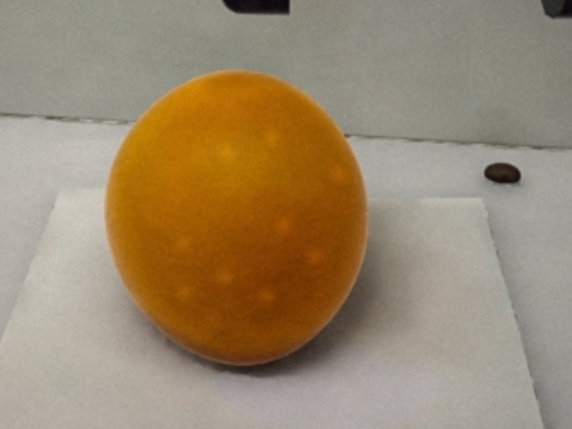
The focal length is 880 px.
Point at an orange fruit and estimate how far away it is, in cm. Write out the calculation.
Location: (204, 237)
Opposite edges: (140, 117), (336, 314)
Size in the image = √((336 − 140)² + (314 − 117)²) = 278 px
True size ≈ 6.3 cm
Depth = focal length × true size ÷ size in the image = 880 × 6.3 ÷ 278 = 19.9 cm
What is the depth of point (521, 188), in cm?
26.3
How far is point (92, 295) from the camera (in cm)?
22.8
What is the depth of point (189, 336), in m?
0.20
